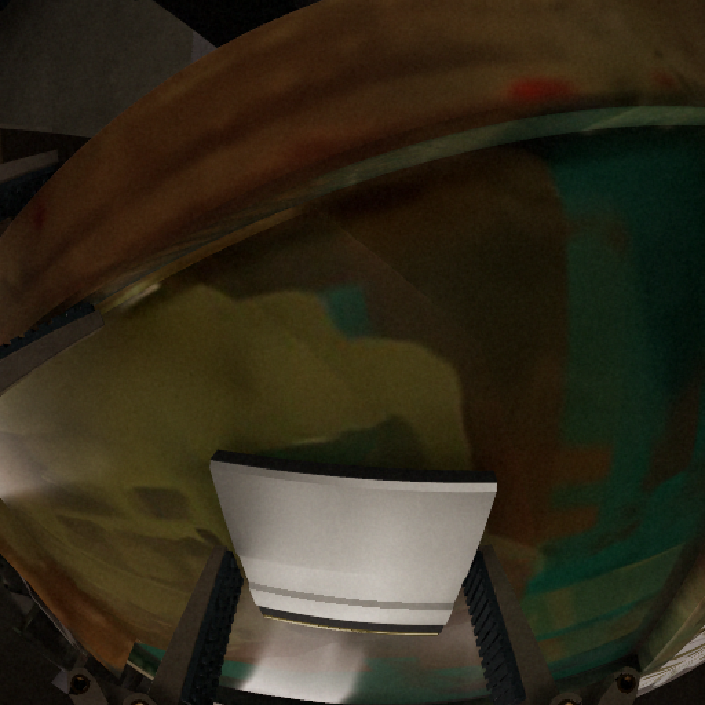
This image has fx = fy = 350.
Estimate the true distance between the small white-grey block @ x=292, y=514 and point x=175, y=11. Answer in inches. ~17.3 inches
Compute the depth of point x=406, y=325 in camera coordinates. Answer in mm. ~82 millimeters
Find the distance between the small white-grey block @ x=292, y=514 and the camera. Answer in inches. ~3.7 inches
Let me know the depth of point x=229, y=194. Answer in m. ~0.055 meters
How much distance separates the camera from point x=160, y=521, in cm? ~12.3 centimeters
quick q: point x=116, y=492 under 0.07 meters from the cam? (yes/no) No
